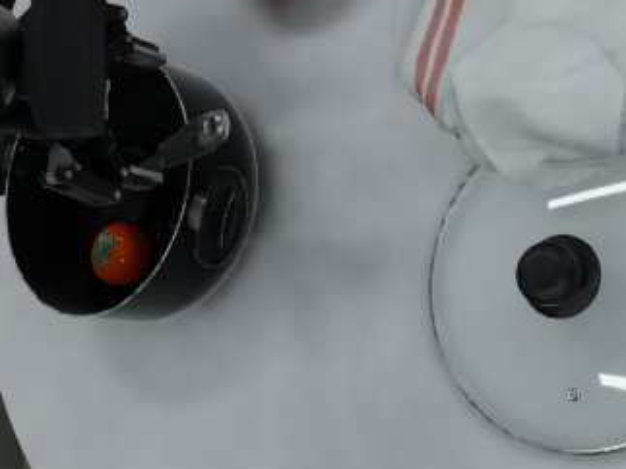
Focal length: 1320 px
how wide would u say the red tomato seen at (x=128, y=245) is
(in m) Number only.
0.06
